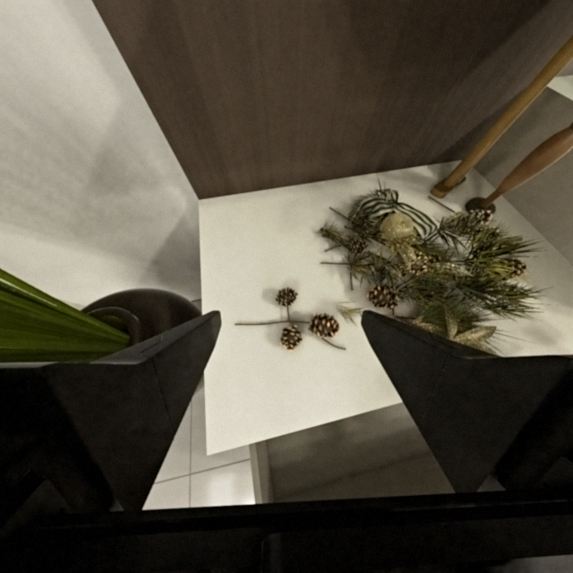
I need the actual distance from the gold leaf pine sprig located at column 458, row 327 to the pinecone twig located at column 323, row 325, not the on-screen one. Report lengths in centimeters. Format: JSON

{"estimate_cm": 22.7}

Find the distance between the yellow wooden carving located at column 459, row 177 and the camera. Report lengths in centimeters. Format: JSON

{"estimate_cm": 45.2}

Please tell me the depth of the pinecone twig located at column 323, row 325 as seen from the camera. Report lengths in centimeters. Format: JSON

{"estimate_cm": 30.8}

